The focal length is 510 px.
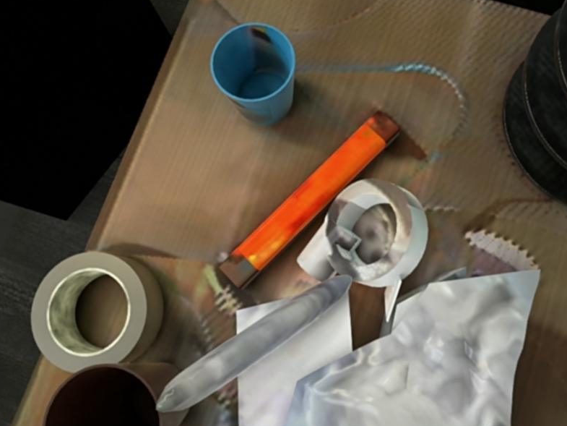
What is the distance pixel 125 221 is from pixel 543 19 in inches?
19.43

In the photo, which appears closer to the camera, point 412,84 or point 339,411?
point 339,411

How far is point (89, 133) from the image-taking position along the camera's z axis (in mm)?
1122

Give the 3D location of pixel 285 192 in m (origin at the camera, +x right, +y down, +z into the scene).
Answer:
(0.002, -0.022, 0.523)

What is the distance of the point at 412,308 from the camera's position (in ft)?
1.35

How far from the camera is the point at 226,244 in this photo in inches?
20.44

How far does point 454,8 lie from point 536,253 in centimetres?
27.4

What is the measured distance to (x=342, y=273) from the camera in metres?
0.45

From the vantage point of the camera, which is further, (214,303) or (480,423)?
(214,303)

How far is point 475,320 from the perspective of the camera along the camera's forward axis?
0.40m

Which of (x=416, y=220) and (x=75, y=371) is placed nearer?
(x=416, y=220)

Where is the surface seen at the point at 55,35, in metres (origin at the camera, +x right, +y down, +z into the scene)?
(-0.391, -0.305, 0.866)

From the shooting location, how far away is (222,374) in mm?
369

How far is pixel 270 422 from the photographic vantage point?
42.0cm

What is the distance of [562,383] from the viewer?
0.47 m

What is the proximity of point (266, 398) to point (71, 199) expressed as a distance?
961 mm

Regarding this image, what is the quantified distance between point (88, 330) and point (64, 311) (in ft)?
0.11

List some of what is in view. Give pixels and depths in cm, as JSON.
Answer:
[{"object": "small cyan cup", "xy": [266, 63], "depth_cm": 52.8}]
